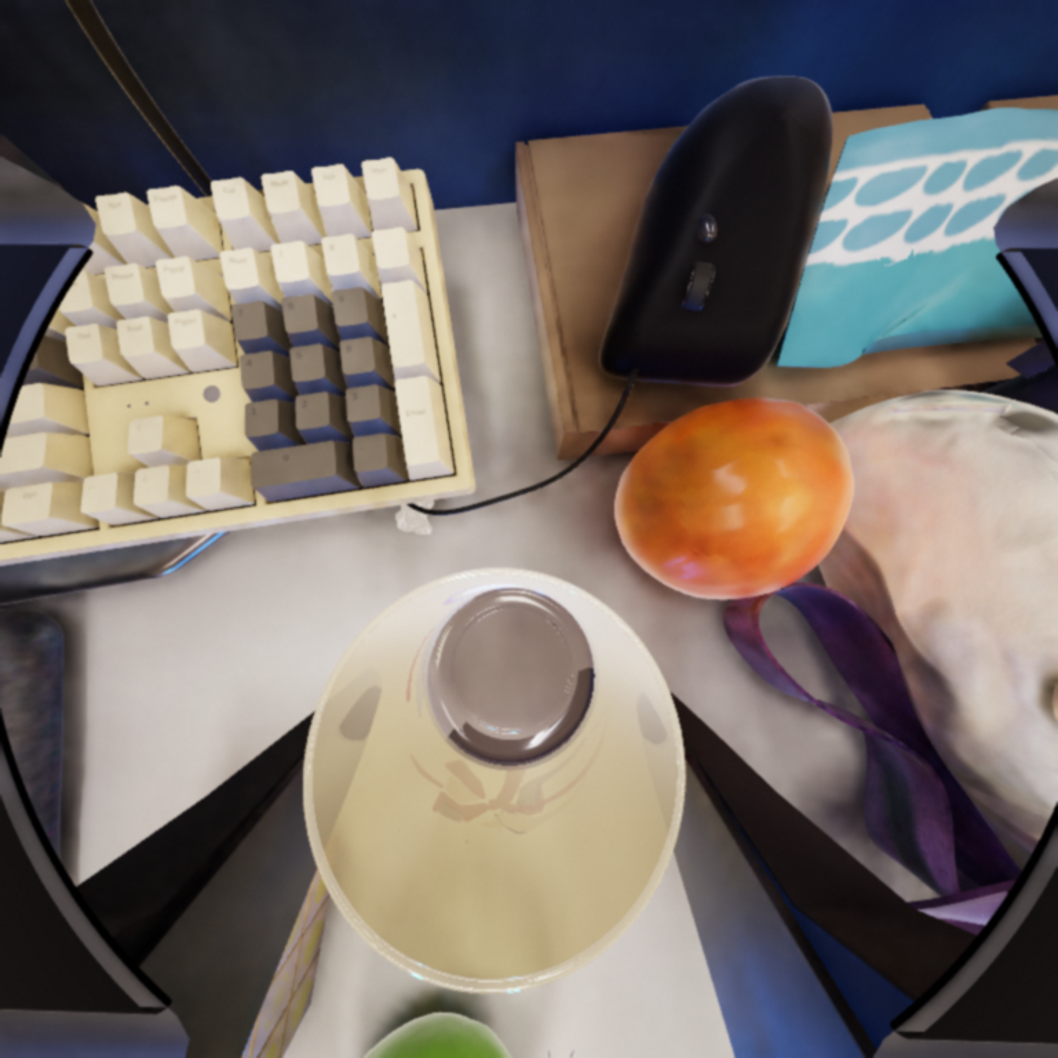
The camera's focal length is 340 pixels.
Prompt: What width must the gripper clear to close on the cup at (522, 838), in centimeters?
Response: Around 8.0 cm.

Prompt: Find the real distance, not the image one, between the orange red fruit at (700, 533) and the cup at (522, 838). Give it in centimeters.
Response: Around 10.4 cm.

